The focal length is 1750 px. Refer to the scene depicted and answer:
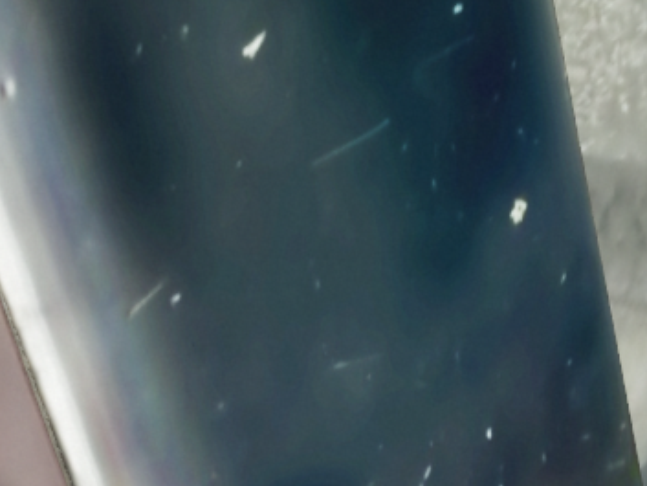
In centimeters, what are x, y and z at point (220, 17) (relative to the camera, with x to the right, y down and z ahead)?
(-4.7, -10.3, 81.0)

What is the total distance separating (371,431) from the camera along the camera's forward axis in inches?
36.59

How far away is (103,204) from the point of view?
769mm

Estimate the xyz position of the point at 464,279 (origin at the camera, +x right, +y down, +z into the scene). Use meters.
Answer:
(0.077, 0.020, 0.974)

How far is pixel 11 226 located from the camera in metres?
0.743

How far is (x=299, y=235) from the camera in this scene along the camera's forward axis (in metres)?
0.868

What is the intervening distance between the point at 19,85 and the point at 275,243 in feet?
0.582

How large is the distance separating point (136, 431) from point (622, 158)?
3.998ft

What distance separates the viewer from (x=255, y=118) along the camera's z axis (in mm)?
835

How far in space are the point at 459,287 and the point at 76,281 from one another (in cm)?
27.5

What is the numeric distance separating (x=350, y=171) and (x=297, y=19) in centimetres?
8.7

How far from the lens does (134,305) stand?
31.12 inches

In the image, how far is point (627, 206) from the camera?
1.959 meters

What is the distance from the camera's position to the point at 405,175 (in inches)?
36.40

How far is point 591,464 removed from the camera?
1.094 meters

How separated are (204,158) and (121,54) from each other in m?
0.071

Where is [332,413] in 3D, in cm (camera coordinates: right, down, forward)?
(0.5, 8.8, 90.4)
